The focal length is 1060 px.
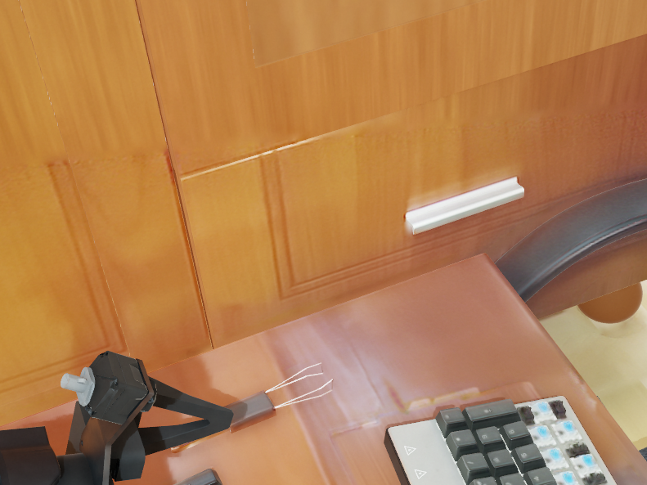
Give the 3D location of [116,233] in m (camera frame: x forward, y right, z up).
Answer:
(0.796, -0.155, 0.007)

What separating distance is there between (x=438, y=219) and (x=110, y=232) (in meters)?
0.277

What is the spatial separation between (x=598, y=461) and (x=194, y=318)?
0.355 m

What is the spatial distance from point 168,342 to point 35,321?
0.387 ft

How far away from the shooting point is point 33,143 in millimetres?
719

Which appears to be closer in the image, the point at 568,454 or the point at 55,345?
the point at 568,454

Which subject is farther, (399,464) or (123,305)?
(123,305)

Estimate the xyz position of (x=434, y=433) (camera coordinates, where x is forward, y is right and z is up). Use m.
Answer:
(0.711, 0.075, -0.129)

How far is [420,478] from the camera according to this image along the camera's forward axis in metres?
0.682

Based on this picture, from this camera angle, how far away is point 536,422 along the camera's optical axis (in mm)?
724

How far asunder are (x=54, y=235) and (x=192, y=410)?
0.209 m

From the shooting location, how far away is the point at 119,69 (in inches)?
27.68

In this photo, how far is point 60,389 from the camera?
88.7 cm

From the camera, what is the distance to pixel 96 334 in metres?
0.863

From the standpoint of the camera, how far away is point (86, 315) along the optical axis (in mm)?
844

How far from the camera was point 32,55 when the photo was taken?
675 millimetres

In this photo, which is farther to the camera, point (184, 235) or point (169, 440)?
point (184, 235)
